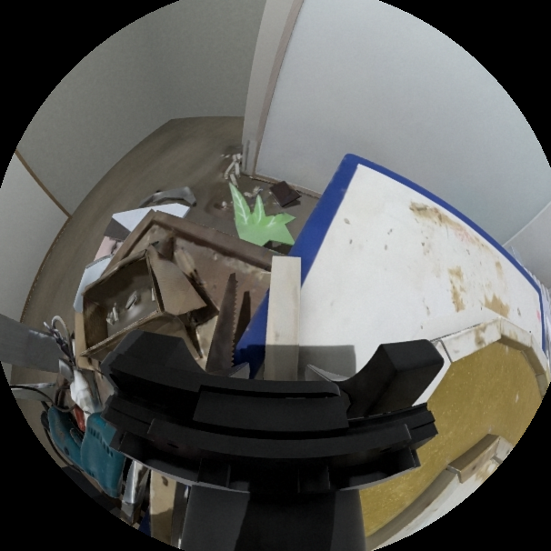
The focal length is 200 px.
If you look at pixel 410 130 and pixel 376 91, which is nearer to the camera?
pixel 376 91

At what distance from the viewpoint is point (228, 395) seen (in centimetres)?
3.4

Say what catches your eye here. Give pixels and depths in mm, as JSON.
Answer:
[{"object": "hand saw", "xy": [216, 359], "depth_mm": 162}, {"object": "light wooden block", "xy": [287, 306], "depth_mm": 165}]

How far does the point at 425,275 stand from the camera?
20.1 centimetres

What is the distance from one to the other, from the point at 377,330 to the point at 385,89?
0.780 metres

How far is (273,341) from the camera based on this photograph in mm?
154

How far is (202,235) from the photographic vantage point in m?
0.287

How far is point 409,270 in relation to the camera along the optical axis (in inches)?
8.04

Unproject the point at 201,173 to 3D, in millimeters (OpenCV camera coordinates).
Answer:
(-536, -735, 1254)

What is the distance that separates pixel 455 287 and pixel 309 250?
0.211m

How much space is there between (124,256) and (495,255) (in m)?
0.689

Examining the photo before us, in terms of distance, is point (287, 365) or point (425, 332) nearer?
point (287, 365)

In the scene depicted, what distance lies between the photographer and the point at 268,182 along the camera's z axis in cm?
114.5

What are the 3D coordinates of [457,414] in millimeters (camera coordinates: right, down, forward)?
(206, 158, 120)

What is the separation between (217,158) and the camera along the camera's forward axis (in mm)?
1314

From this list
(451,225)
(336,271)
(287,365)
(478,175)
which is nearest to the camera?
(287,365)

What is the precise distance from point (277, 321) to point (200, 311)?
139 millimetres

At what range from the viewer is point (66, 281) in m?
0.995
